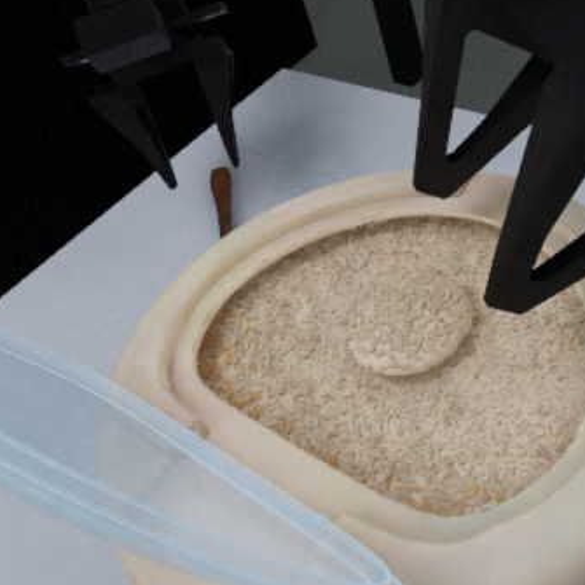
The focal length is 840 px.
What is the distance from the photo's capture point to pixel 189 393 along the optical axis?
30.1 cm

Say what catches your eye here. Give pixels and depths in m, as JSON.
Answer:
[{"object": "brown wooden spoon", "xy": [217, 178], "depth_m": 0.648}]

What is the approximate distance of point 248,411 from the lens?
0.302 m

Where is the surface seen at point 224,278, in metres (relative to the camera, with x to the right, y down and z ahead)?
(-0.027, -0.006, 0.339)

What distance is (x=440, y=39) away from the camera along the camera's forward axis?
261 millimetres

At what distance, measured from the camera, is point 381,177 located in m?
0.343

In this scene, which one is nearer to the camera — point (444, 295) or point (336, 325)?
point (444, 295)

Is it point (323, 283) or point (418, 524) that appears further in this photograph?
point (323, 283)

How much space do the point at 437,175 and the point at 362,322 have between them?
5.8 centimetres

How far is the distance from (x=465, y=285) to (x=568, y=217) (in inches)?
1.78

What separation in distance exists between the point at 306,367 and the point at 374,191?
0.264 feet

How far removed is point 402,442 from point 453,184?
93 millimetres

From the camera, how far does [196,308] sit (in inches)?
13.04

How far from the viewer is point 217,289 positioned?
1.101 ft

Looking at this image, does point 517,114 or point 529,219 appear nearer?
point 529,219

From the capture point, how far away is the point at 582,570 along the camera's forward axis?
214 mm

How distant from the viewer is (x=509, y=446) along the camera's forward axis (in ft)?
0.850

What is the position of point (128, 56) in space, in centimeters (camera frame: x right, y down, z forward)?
(-8.9, -12.8, 45.6)
